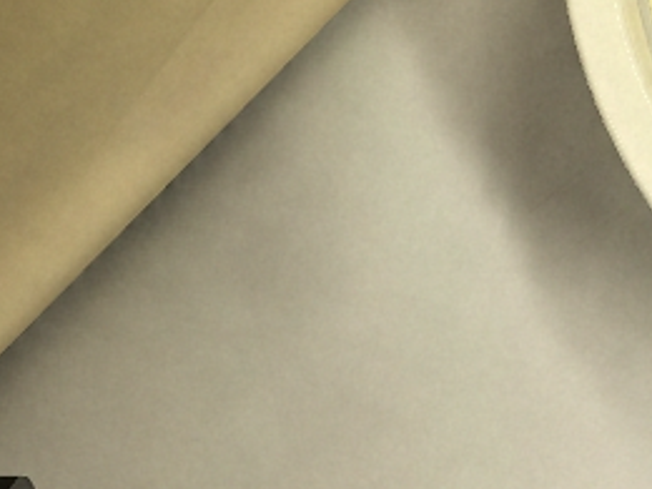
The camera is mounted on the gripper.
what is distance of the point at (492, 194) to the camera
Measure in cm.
27.0 cm

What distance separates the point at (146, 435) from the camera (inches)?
11.0 in

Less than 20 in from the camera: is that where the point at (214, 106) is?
Yes

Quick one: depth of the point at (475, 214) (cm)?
27.0 cm

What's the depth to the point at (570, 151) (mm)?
268 mm

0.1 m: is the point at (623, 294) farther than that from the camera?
Yes

